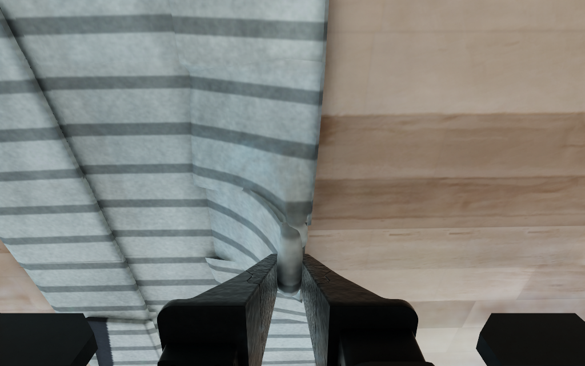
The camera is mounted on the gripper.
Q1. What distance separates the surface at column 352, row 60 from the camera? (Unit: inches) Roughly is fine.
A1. Roughly 7 in from the viewpoint.

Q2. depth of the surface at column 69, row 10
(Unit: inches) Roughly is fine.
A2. Around 6 in.

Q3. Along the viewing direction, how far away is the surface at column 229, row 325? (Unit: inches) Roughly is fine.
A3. Depth: 4 in.

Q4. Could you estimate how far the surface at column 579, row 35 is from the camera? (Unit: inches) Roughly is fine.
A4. 6 in.

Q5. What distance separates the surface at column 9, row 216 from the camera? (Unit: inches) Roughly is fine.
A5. It's about 8 in away.

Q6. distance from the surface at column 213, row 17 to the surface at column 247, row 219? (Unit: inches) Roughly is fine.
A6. Around 4 in.

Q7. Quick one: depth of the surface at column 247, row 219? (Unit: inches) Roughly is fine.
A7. Looks like 8 in.

